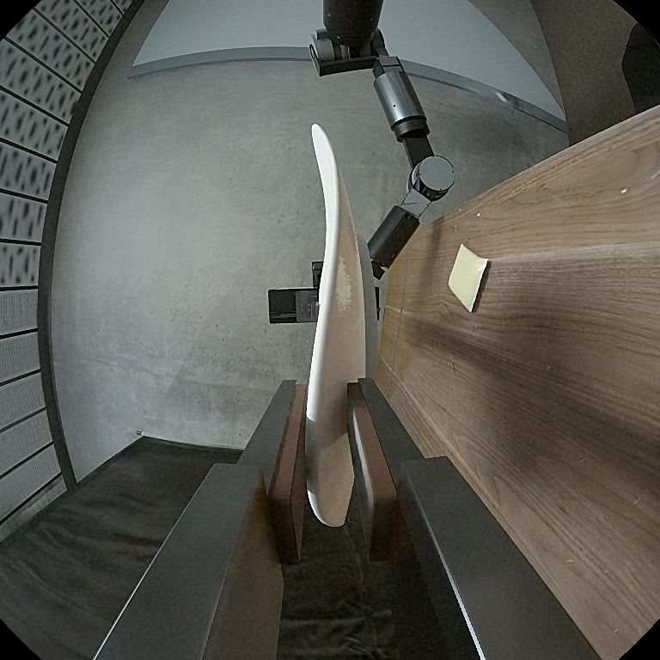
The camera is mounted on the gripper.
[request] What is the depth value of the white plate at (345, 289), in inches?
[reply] It's about 3.1 in away.
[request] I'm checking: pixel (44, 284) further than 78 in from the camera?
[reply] no
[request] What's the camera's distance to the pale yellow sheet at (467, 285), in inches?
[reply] It's about 15.7 in away.
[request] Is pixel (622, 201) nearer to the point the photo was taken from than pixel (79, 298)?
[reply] yes
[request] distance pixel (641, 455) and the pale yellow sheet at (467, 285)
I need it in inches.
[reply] They're about 12.8 in apart.
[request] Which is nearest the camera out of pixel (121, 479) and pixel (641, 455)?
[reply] Pixel (641, 455) is the nearer one.
